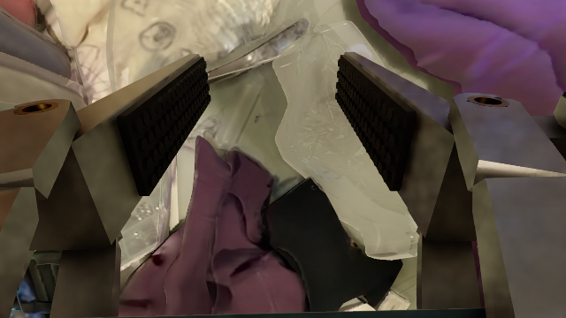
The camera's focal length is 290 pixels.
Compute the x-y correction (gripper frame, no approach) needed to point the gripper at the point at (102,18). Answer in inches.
Left by 5.6 in, up by 0.7 in.
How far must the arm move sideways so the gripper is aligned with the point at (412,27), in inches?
Right by 3.7 in.
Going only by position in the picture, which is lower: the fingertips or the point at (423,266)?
The point at (423,266).
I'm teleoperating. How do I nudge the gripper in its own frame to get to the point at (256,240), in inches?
Left by 0.7 in, down by 5.8 in, forward by 2.0 in.
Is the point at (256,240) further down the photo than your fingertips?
Yes.
